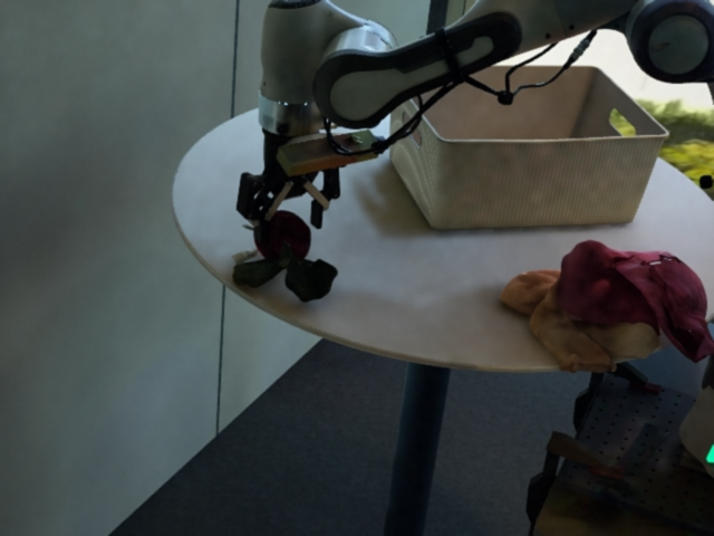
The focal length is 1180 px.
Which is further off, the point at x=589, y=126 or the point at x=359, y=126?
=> point at x=589, y=126
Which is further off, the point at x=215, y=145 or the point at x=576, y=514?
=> point at x=215, y=145
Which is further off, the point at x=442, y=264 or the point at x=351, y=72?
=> point at x=442, y=264
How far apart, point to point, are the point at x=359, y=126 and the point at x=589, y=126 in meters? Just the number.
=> 0.72
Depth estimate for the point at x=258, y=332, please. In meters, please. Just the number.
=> 3.04
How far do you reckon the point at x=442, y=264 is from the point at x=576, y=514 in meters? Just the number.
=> 0.40
